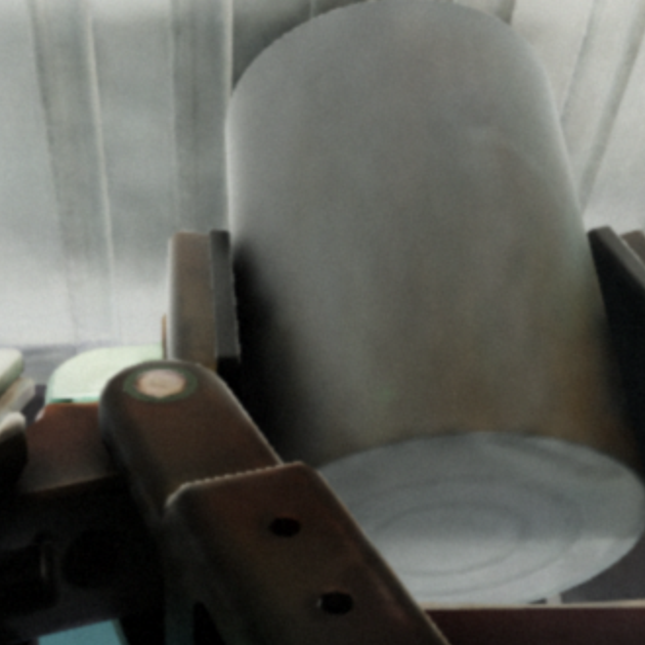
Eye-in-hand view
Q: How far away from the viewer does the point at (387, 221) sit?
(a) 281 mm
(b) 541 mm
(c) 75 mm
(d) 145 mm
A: d
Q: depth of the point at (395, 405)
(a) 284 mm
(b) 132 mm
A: b
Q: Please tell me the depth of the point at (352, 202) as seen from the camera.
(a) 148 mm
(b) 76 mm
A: a
